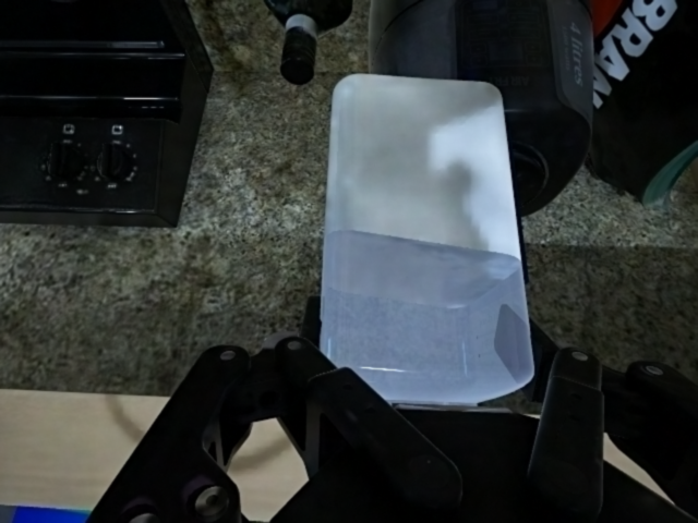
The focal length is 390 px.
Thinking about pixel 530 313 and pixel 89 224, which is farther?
pixel 89 224

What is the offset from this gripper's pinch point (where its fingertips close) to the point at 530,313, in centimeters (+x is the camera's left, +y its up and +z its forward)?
(-23.1, -5.1, 37.7)

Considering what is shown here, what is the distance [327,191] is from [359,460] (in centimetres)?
10.1

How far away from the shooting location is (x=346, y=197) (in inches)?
5.66

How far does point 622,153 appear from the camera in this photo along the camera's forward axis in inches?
21.53

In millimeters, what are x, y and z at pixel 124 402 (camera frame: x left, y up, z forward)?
(149, -94, 258)

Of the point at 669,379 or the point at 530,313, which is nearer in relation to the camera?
the point at 669,379

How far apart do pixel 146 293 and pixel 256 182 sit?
9.52 inches

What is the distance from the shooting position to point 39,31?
614mm

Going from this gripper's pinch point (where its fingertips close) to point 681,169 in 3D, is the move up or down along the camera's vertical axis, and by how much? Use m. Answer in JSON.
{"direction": "up", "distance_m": 0.126}

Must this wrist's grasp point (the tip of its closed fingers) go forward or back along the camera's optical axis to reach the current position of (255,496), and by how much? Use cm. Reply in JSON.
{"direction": "forward", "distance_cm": 6.4}

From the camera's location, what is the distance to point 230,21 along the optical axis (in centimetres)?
63.7

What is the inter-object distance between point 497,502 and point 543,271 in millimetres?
562

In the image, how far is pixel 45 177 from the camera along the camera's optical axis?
56.3 cm

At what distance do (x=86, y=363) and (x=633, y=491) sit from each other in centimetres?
63.8

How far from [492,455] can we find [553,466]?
14 millimetres

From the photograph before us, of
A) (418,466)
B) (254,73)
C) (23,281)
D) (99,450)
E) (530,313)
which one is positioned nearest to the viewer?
(418,466)

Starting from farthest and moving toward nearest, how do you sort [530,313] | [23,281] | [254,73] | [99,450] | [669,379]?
[254,73] → [23,281] → [530,313] → [99,450] → [669,379]

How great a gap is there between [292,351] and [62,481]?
0.235m

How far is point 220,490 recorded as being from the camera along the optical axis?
6.9 centimetres

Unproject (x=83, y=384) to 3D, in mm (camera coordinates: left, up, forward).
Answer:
(366, -169, 533)

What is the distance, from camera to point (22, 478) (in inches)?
9.58

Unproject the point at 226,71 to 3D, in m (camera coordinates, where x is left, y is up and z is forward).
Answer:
(0.233, 0.362, 0.736)

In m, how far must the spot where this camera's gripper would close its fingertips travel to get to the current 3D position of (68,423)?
0.242

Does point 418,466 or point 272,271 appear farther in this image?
point 272,271

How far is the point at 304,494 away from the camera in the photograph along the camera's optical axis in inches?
2.87

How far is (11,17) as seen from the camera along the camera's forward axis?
1.951 feet
